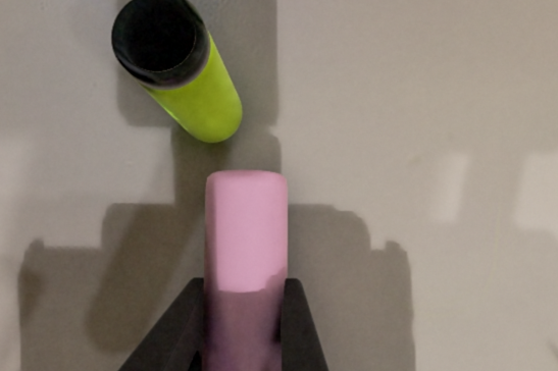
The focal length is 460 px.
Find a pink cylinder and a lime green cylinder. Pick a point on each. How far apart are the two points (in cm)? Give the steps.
Pink cylinder: pixel (240, 242), depth ~ 9.1 cm
Lime green cylinder: pixel (193, 70), depth ~ 8.4 cm
Difference in the image plane ~ 3.3 cm
Depth difference = 9.1 - 8.4 = 0.7 cm
Distance = sqrt(difference in the image plane**2 + depth difference**2) = sqrt(3.3**2 + 0.7**2) = 3.4 cm
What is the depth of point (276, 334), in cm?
9.3
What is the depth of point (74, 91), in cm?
13.2
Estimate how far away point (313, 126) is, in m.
0.13
